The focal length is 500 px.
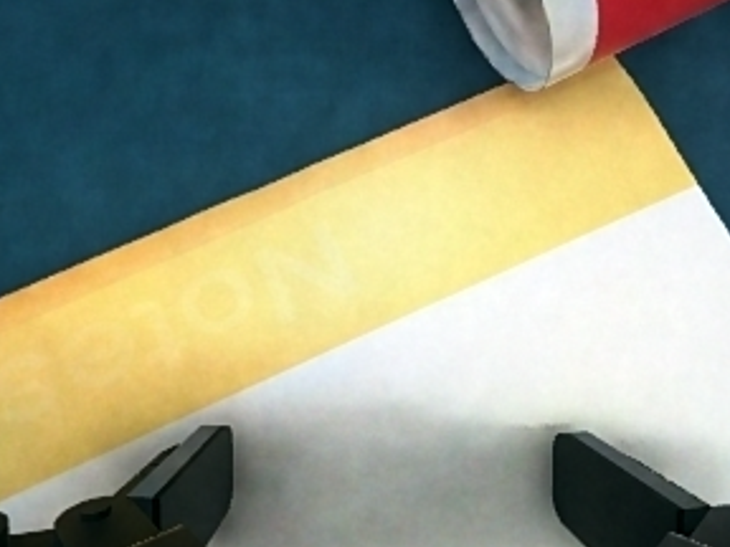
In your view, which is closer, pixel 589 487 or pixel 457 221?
pixel 589 487

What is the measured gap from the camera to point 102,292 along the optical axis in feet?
0.447

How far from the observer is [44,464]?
0.437ft

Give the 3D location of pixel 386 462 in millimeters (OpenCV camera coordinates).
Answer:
(6, 48, 133)

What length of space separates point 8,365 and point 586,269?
15.6 centimetres

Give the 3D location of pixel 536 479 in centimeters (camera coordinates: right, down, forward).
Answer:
(4.3, 5.2, 13.0)

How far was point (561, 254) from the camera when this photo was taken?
0.135 meters

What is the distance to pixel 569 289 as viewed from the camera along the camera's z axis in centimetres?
13.4

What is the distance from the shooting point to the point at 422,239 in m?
0.137

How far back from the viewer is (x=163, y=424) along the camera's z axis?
0.134m

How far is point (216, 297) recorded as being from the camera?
0.448 ft

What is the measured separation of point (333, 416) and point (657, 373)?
0.277 ft

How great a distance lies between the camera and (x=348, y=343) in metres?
0.135

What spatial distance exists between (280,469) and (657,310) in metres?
0.107

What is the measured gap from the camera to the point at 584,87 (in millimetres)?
141

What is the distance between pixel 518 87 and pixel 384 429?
3.97 inches

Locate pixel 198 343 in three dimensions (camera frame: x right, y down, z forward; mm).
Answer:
(-45, 18, 136)

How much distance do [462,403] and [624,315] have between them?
49mm

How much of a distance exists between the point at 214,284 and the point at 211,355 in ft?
0.062
